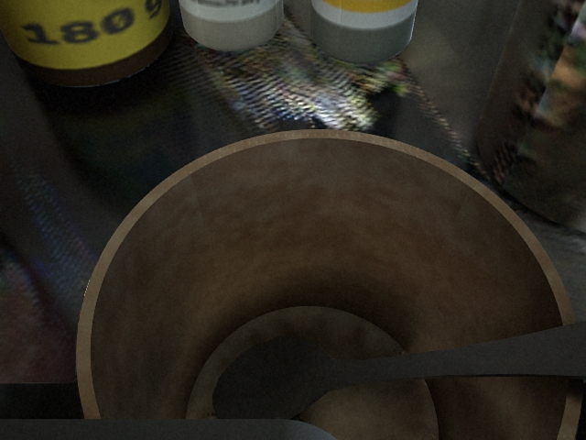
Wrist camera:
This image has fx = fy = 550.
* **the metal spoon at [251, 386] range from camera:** 14 centimeters
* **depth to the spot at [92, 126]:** 21 centimeters
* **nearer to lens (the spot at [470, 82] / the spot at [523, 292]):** The spot at [523, 292]
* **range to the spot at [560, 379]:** 8 centimeters
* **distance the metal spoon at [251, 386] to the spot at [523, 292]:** 7 centimeters
